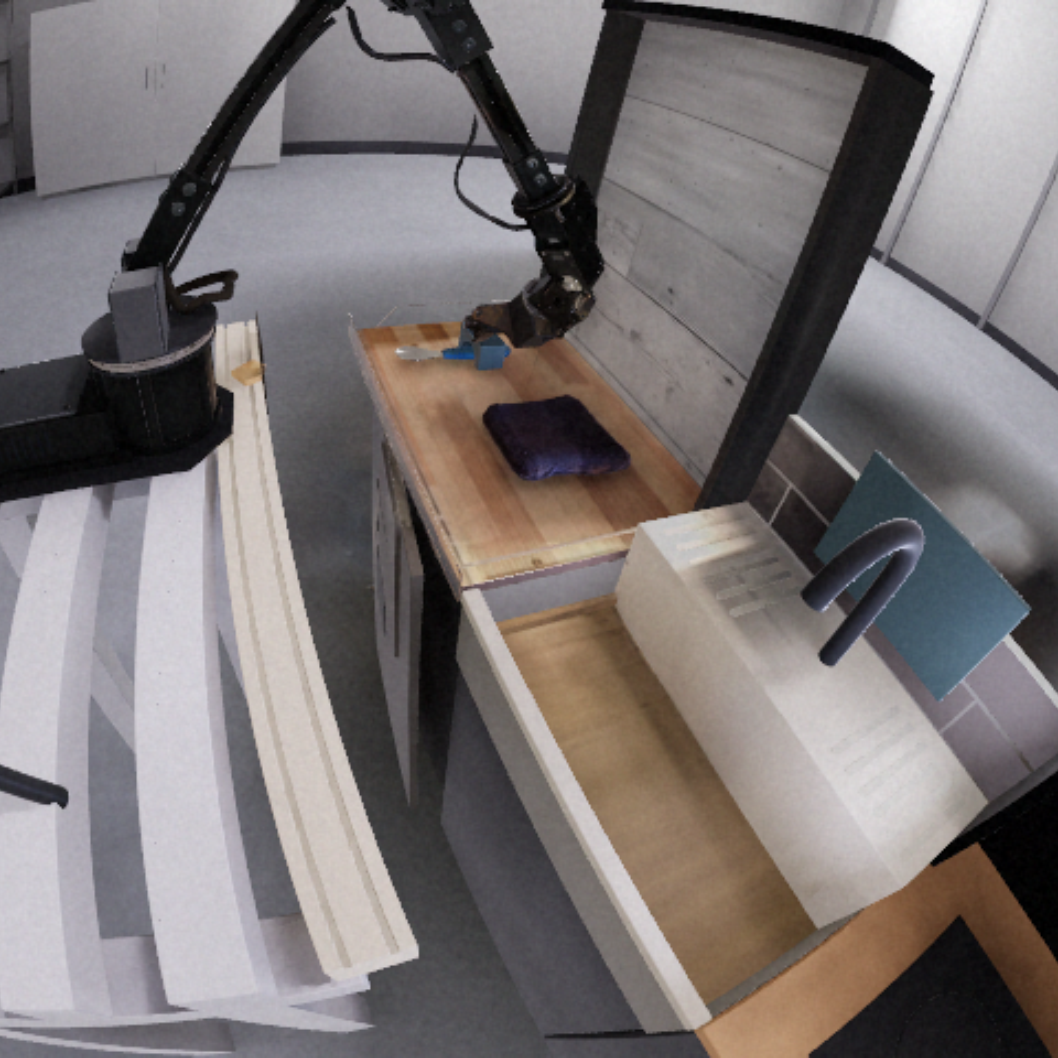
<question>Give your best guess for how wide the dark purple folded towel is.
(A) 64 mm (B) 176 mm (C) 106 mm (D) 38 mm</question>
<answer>C</answer>
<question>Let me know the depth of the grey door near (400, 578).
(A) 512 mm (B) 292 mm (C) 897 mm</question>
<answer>A</answer>
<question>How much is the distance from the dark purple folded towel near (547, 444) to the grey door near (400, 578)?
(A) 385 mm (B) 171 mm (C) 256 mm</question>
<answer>B</answer>
